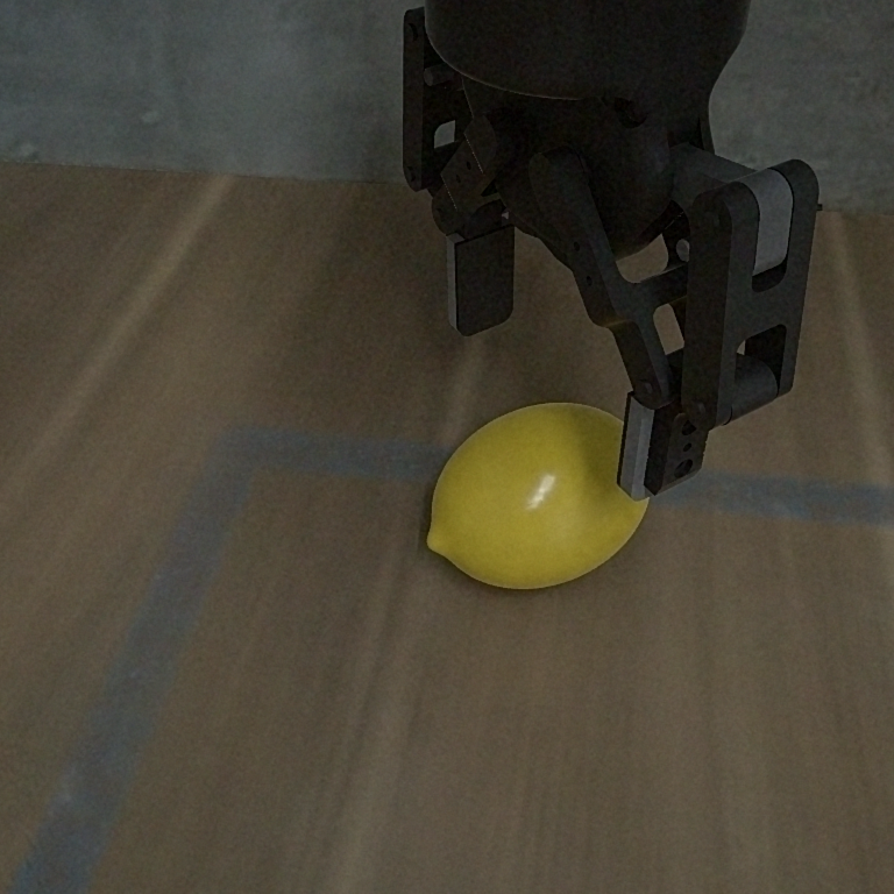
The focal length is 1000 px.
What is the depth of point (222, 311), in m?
0.493
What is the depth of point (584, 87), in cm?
21.1
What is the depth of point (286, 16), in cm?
53.5
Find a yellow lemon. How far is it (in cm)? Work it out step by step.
Location: (565, 508)
Edges: (502, 415), (559, 584)
Apparent span = √((559 - 502)² + (584 - 415)²) = 178 px
Physical span ≈ 6.0 cm
Depth = focal length · physical span / apparent span = 1000 · 6.0 / 178 = 33.7 cm
